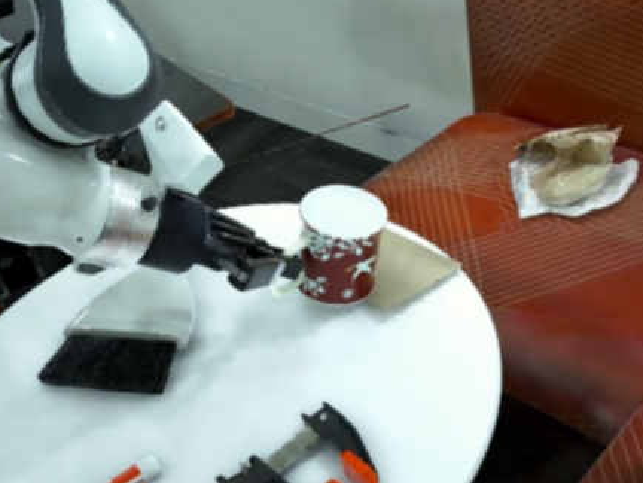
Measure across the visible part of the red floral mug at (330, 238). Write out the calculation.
Real span ≈ 12.7 cm
Edges: (318, 302), (341, 184)
Span in pixels = √((341 − 318)² + (302 − 184)²) = 120 px
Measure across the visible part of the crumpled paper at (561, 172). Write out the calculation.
Real span ≈ 21.3 cm
Edges: (512, 179), (639, 163)
Span in pixels = √((639 − 512)² + (179 − 163)²) = 128 px
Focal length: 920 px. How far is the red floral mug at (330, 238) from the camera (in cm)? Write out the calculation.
Depth = focal length × real span / span in pixels = 920 × 12.7 / 120 = 97.4 cm
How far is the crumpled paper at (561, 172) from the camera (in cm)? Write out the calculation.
Depth = focal length × real span / span in pixels = 920 × 21.3 / 128 = 153.1 cm
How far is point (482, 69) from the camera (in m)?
1.797
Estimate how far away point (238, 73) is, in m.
2.833
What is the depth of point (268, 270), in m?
0.879
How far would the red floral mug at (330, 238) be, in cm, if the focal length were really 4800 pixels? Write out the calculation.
Depth = focal length × real span / span in pixels = 4800 × 12.7 / 120 = 508.0 cm
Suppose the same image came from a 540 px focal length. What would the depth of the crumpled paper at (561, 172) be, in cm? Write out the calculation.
Depth = focal length × real span / span in pixels = 540 × 21.3 / 128 = 89.9 cm
